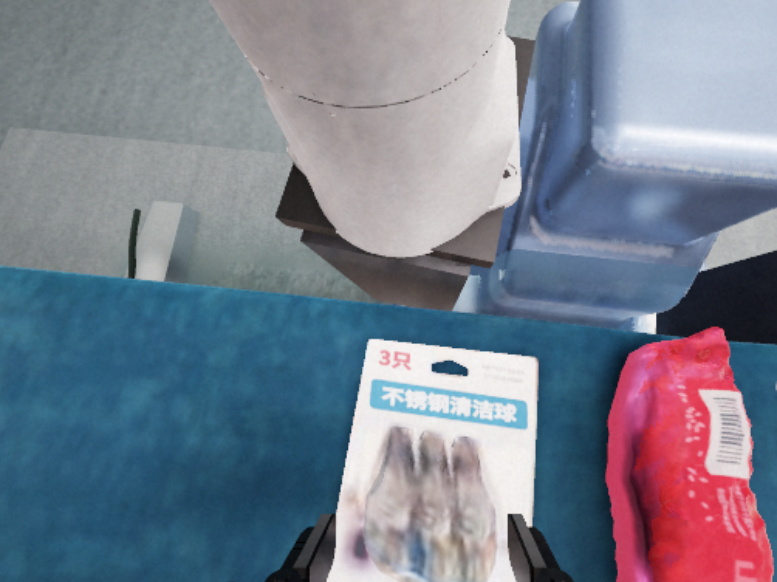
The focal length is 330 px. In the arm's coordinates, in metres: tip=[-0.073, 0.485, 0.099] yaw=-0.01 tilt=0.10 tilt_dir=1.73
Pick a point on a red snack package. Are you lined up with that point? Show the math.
Red snack package: pixel (705, 469)
Going straight down, the gripper lands at: (424, 493)
Error right in the image ≈ 0.153 m
Error up in the image ≈ 0.026 m
Image right, in the arm's axes = (cos(yaw), sin(yaw)) = (cos(-0.01), sin(-0.01)) = (1.000, -0.010)
Image up, in the arm's axes = (-sin(yaw), cos(yaw)) = (0.010, 1.000)
Move = error right * image right + error up * image up = 0.153 * (1.000, -0.010) + 0.026 * (0.010, 1.000) = (0.153, 0.024) m
Target = tip + move = (-0.073, 0.485) + (0.153, 0.024) = (0.080, 0.509) m
Distance to move = sqrt(0.153^2 + 0.024^2) = 0.155 m
Lined up (within 0.02 m)? 0.155 >= 0.02, so no
